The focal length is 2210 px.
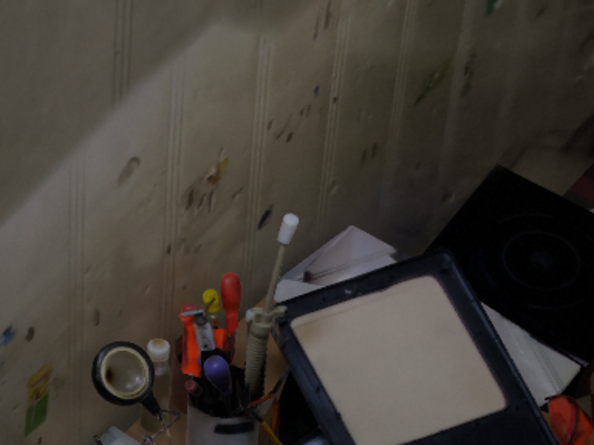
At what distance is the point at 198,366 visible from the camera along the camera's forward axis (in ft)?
8.959

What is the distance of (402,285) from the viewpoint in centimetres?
291.6

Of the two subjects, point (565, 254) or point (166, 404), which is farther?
point (565, 254)

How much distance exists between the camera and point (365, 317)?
112.88 inches

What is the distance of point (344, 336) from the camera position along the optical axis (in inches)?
111.80

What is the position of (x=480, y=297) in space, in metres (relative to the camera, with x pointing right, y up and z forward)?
(0.260, -0.106, 3.134)

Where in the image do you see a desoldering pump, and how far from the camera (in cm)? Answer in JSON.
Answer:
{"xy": [257, 339], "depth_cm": 268.3}

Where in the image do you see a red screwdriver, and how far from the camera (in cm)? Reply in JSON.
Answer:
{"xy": [232, 302], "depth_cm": 278.2}

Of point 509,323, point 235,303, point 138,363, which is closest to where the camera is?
point 138,363

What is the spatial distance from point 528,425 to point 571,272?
1.561 ft

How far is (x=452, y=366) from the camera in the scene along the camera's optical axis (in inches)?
112.02

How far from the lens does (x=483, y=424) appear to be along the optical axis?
9.176 feet

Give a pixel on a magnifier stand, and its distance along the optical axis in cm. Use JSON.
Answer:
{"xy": [118, 376], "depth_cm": 259.2}

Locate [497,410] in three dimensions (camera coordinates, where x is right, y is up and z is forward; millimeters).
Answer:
(255, -239, 2815)

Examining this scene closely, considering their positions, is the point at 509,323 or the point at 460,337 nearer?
the point at 460,337

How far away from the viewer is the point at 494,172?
3359mm

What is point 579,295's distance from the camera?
3.207m

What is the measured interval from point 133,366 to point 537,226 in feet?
2.942

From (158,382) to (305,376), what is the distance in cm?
18.5

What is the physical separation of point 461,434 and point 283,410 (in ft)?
0.760
